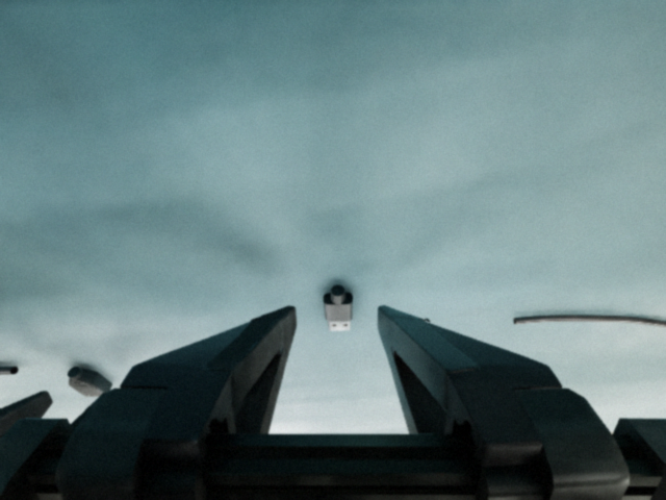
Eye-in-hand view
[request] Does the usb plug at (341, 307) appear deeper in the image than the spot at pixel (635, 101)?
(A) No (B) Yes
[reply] B
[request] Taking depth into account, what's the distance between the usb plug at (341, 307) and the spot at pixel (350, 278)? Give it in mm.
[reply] 16mm.
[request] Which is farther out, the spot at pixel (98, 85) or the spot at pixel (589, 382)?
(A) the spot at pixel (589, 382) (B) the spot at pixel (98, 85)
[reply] A
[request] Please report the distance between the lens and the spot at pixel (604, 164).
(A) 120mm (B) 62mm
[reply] A
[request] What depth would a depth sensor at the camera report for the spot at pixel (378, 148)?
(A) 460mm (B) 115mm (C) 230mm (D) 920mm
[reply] B
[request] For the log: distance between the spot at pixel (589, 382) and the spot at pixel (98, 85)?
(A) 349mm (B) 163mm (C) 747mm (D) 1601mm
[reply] A
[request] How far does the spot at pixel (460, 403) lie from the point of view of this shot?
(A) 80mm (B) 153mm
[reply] A
